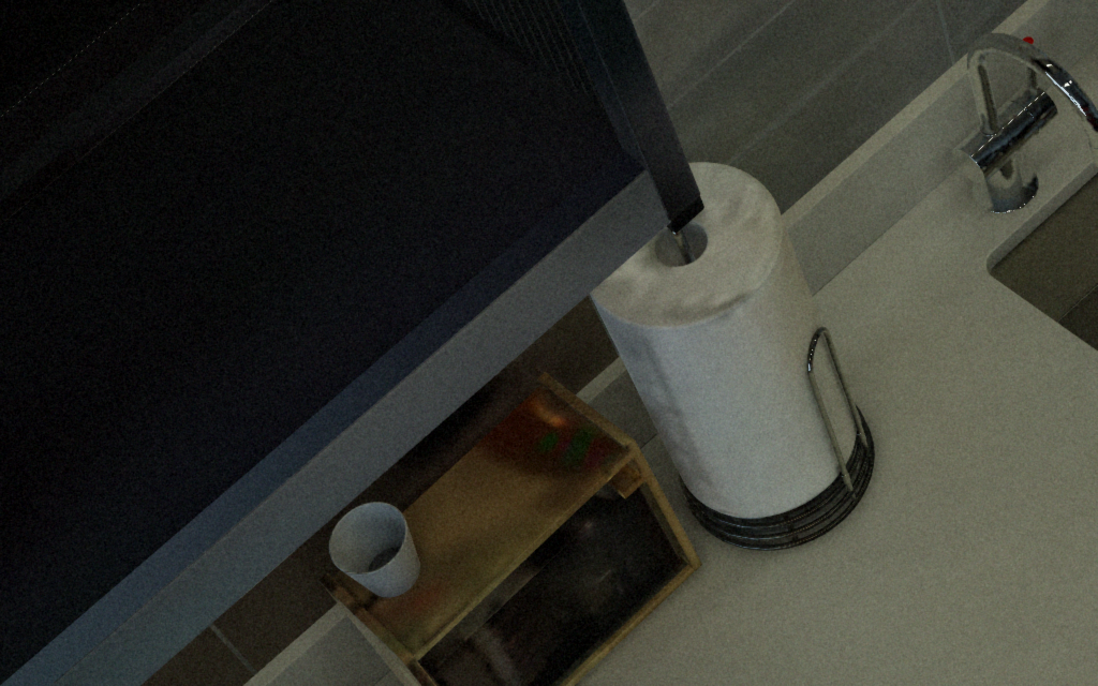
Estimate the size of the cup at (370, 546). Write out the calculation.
Physical size ~ 7.5 cm
Edge pixels: (357, 506), (388, 597)
Size in the image = sqrt((388 - 357)**2 + (597 - 506)**2) = 96 px
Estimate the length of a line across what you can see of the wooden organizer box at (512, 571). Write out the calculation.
Physical size ~ 25.9 cm
Edge pixels: (397, 678), (642, 452)
Size in the image = sqrt((642 - 397)**2 + (678 - 452)**2) = 333 px
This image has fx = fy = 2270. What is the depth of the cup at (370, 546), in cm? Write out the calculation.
Depth = focal length * physical size / size in the image = 2270 * 7.5 / 96 = 177.3 cm
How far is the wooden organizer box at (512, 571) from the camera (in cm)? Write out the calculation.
Depth = focal length * physical size / size in the image = 2270 * 25.9 / 333 = 176.6 cm
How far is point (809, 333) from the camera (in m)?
1.73
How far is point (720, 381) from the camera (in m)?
1.70
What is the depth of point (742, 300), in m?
1.64
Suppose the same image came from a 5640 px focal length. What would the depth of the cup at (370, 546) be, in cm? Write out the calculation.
Depth = focal length * physical size / size in the image = 5640 * 7.5 / 96 = 440.6 cm
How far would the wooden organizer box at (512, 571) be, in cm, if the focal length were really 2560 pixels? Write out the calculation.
Depth = focal length * physical size / size in the image = 2560 * 25.9 / 333 = 199.1 cm
